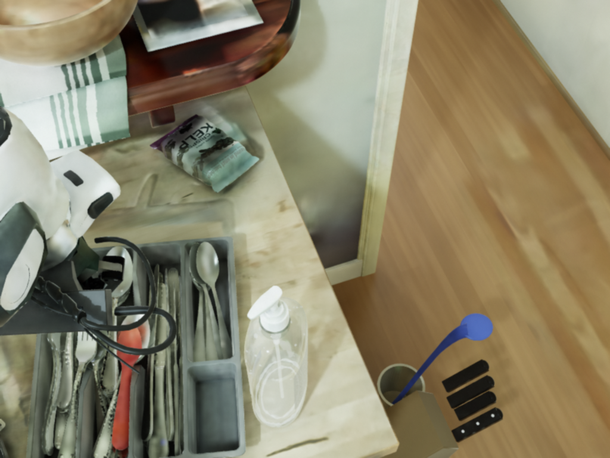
From the kelp snack packet seen at (210, 155) to the knife seen at (147, 423) it is 408 mm.
From the clear pump bottle seen at (277, 371) to the silver utensil seen at (66, 370) it is 324 mm.
From the point at (235, 318) to the point at (265, 37) it is 417 mm.
From the point at (159, 434) to the point at (28, 203) it is 405 mm.
From the point at (59, 69) to the point at (115, 270) it is 389 mm.
The clear pump bottle seen at (277, 371) appears at a camera distance of 799 mm.
The distance between the lens and the knife seen at (147, 423) is 924 mm.
